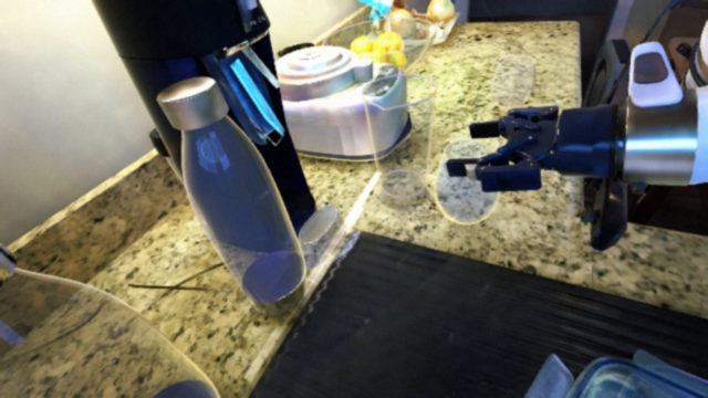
Work out how far the clear bottle at (239,199) is from the camera's viewpoint.
[a] 14.5 cm
[b] 3.5 cm
[c] 7.1 cm
[d] 29.6 cm
d
What depth does the camera see the tall clear container at (396,126) at?
[a] 42.7 cm
[b] 139.3 cm
[c] 77.2 cm
a
Along the viewing direction, how far away is the small clear glass at (518,86)?
[a] 22.8 cm
[b] 66.0 cm
[c] 38.8 cm
b
Is it more than 200 cm from the camera to the spot at pixel (462,48)?
[a] Yes
[b] No
b
How far away does the spot at pixel (270,55) sit from the point where this was shot?
[a] 25.1 cm
[b] 41.2 cm
b
distance camera the spot at pixel (705,192)
[a] 79.7 cm
[b] 38.8 cm
[c] 163.7 cm
c
Length of the straight line joining the clear bottle at (239,199) and the small clear glass at (518,86)?
[a] 12.5 cm
[b] 35.6 cm
[c] 60.0 cm
[d] 21.1 cm
c
